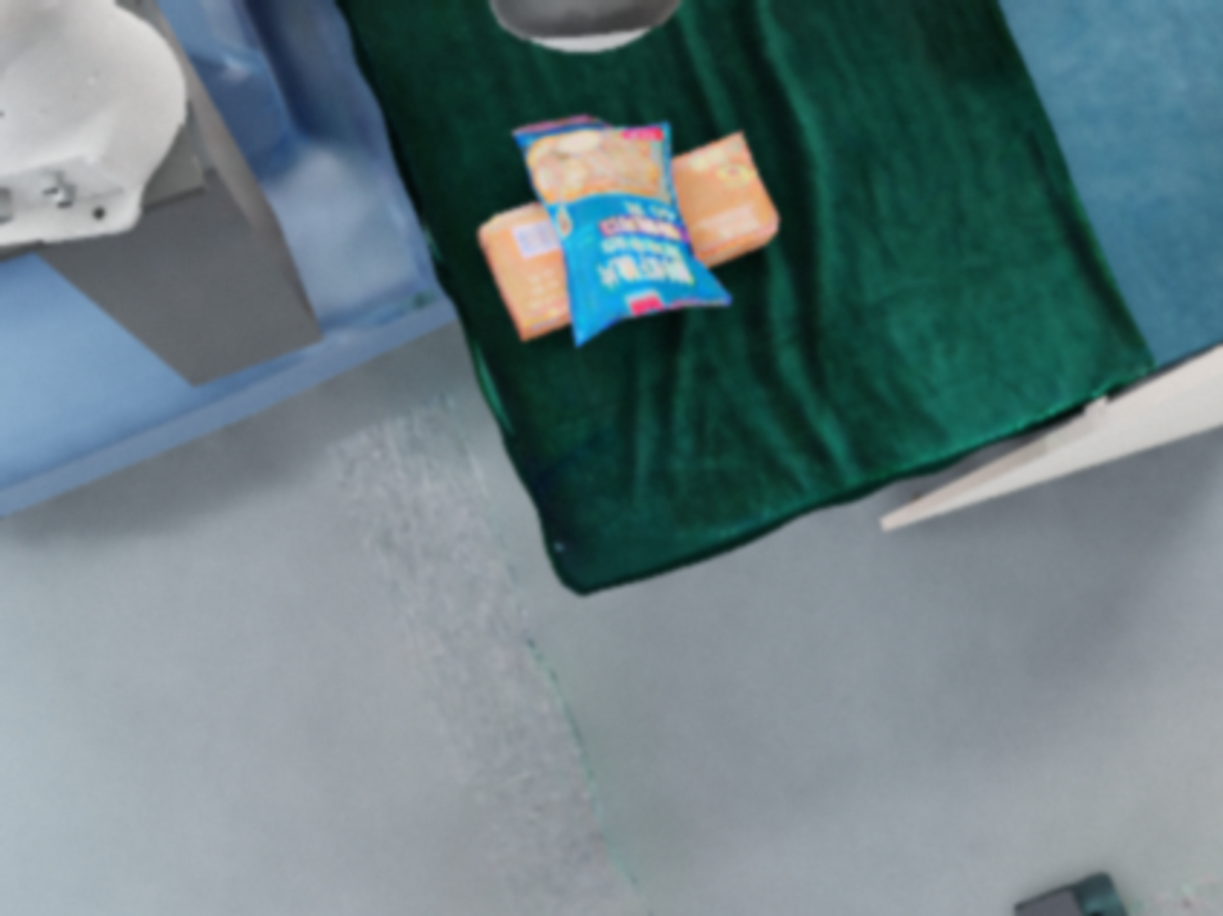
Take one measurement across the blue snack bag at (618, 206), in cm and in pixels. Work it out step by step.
Real size ≈ 16.4 cm
Edges: (592, 115), (650, 311)
Size in pixels = √((650 − 592)² + (311 − 115)²) = 204 px
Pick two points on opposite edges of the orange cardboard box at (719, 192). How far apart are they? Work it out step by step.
Real size ≈ 9.1 cm
Edges: (701, 148), (744, 253)
Size in pixels = √((744 − 701)² + (253 − 148)²) = 113 px
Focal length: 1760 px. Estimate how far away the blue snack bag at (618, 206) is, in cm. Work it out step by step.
Depth = focal length × real size / size in pixels = 1760 × 16.4 / 204 = 141.5 cm
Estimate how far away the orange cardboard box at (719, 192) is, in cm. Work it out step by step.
Depth = focal length × real size / size in pixels = 1760 × 9.1 / 113 = 141.7 cm
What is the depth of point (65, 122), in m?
1.072
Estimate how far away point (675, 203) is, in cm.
136.8
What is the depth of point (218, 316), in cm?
157.7
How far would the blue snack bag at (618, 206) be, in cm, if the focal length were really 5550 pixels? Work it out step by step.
Depth = focal length × real size / size in pixels = 5550 × 16.4 / 204 = 446.2 cm
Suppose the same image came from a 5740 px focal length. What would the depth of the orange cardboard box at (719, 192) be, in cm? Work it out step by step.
Depth = focal length × real size / size in pixels = 5740 × 9.1 / 113 = 462.2 cm
